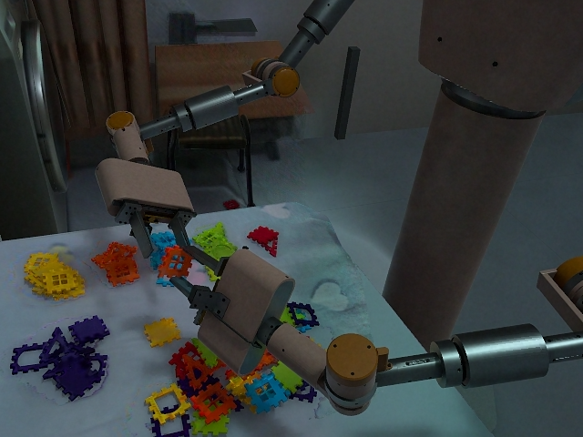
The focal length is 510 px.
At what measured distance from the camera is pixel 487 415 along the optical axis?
129.1 centimetres

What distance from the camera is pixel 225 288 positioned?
67.0cm

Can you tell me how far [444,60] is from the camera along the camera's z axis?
2.687 feet

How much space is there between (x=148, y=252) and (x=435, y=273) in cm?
57.0

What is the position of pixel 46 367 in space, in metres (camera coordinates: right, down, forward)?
(-0.356, 0.217, 0.748)

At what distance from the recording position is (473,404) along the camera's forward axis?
131.2cm

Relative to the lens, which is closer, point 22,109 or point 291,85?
point 291,85

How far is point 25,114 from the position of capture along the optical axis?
1.21m

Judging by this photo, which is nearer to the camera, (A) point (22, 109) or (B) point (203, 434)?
(B) point (203, 434)

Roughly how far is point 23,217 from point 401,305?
1.00 meters

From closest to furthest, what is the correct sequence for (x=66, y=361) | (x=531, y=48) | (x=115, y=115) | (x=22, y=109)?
(x=531, y=48), (x=66, y=361), (x=115, y=115), (x=22, y=109)

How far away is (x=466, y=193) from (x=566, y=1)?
1.134 feet

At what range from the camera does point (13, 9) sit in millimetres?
1308

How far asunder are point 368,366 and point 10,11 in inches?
49.51

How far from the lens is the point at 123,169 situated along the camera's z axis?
0.79 meters

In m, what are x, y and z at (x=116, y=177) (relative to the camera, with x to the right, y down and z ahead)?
(-0.263, -0.061, 0.772)

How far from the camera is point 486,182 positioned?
0.88m
